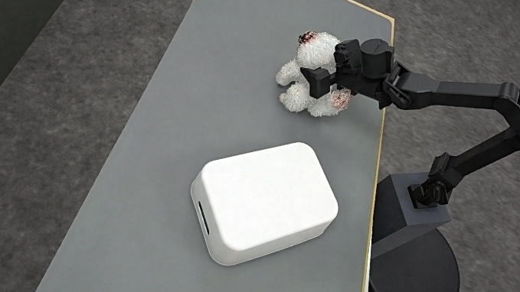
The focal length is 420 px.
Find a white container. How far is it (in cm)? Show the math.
Position in the image: (288, 210)
Edges: (249, 153), (279, 249)
Apparent size = √((279 - 249)² + (249 - 153)²) = 101 px
Actual size ≈ 21.1 cm
Depth = focal length · actual size / apparent size = 420 · 21.1 / 101 = 87.7 cm
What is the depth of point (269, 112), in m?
1.072
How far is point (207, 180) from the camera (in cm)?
82.6
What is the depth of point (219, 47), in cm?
112.4
